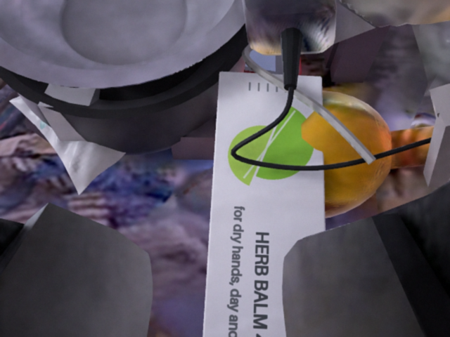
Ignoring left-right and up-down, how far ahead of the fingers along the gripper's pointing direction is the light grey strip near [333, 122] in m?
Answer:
0.097 m.
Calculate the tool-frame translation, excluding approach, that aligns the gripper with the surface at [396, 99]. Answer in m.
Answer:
0.113 m to the right, then 0.047 m down.
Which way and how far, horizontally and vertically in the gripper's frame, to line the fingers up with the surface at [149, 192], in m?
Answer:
0.040 m to the left, then 0.081 m down.
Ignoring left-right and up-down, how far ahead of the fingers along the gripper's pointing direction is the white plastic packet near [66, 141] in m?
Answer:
0.147 m.
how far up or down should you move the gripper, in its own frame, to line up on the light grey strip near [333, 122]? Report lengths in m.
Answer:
0.015 m down.
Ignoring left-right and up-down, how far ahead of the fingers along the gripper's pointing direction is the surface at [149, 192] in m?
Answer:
0.153 m.
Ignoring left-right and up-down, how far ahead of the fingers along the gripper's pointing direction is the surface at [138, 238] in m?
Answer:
0.132 m.
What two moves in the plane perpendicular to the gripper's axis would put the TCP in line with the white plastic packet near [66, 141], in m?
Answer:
0.080 m to the left, then 0.047 m down.
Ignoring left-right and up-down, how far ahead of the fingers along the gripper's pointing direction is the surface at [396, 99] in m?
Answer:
0.211 m.
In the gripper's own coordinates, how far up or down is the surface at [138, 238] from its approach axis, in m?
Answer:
0.098 m down.
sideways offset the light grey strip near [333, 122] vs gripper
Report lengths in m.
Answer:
0.045 m to the right.
